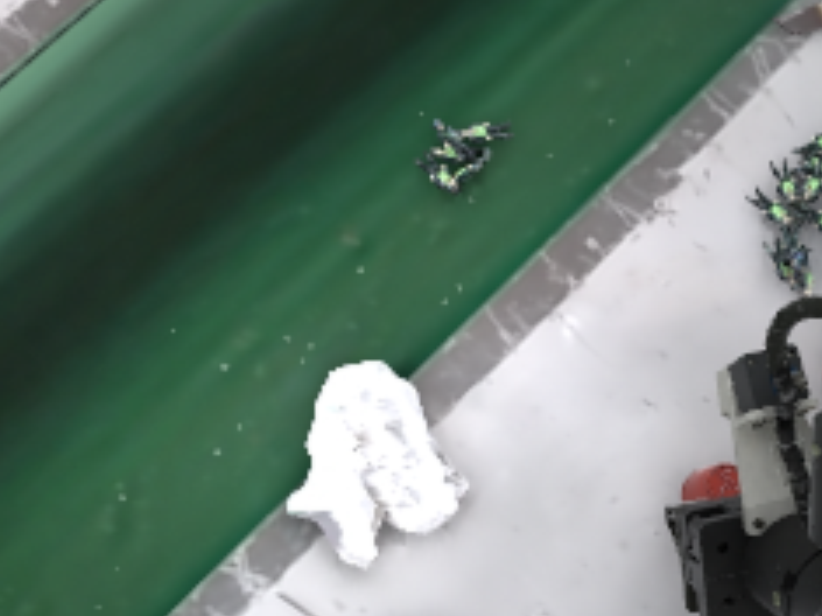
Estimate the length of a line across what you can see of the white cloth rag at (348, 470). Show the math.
Physical size ≈ 9.6 cm
Opposite edges: (290, 504), (426, 425)
Size in the image = √((426 − 290)² + (504 − 425)²) = 157 px
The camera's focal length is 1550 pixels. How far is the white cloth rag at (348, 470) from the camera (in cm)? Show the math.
Depth = focal length × physical size / size in the image = 1550 × 9.6 / 157 = 94.8 cm
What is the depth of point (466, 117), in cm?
102.3
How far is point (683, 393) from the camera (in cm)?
95.9
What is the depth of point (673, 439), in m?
0.95
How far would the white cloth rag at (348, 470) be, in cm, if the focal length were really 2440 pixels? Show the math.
Depth = focal length × physical size / size in the image = 2440 × 9.6 / 157 = 149.2 cm
